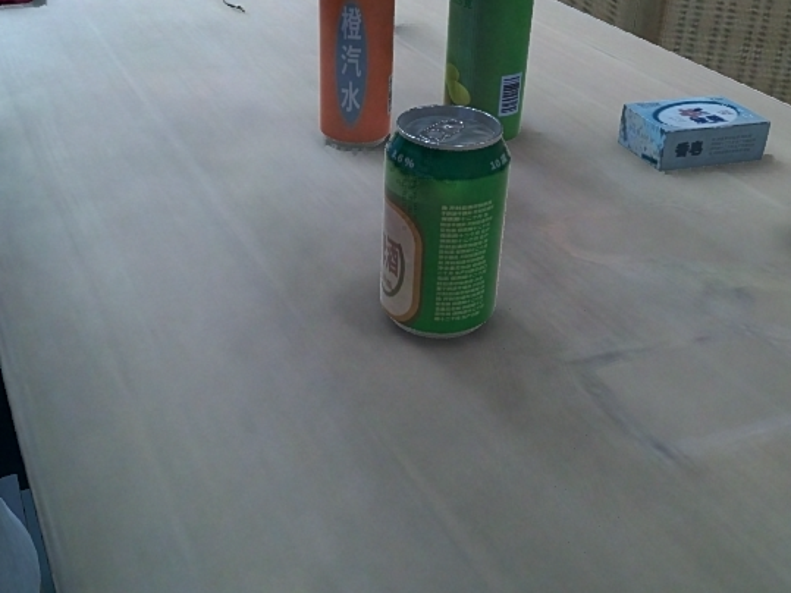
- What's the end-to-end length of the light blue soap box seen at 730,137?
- 4.8 in.
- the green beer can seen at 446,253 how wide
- 2.5 in.
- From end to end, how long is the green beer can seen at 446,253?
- 4.9 in.
